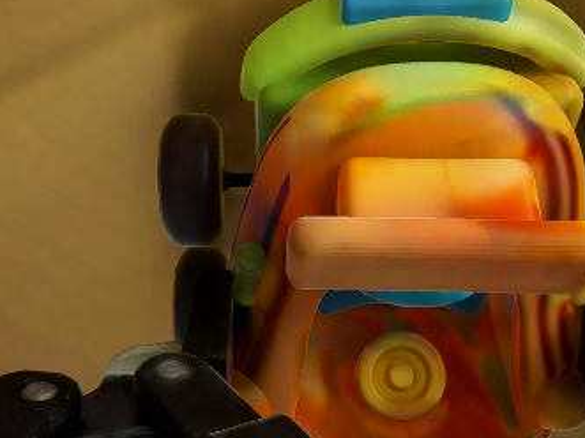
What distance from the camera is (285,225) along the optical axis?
142 millimetres

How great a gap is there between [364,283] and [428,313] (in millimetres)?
62

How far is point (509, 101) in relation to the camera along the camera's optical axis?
0.436 ft

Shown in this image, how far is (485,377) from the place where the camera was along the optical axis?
0.173 meters

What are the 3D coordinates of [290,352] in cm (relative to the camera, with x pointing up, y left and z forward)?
(-2.4, 0.0, 15.4)

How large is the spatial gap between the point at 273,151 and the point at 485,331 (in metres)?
0.069

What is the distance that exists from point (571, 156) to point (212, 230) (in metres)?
0.069

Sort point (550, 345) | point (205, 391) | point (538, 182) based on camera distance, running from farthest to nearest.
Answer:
point (550, 345)
point (538, 182)
point (205, 391)

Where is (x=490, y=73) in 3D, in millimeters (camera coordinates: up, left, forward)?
(23, -31, 136)

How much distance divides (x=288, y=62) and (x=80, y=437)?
7.2cm

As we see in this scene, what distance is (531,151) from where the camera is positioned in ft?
0.439

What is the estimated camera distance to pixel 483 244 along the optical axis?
0.119m

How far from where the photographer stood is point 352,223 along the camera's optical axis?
4.73 inches

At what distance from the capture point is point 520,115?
133 mm

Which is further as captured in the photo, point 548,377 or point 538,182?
point 548,377

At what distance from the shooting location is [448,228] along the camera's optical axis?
120 millimetres

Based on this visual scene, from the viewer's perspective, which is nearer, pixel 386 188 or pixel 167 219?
pixel 386 188

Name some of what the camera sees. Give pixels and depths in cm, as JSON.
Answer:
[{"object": "orange toy car", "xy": [437, 357], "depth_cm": 16.7}]
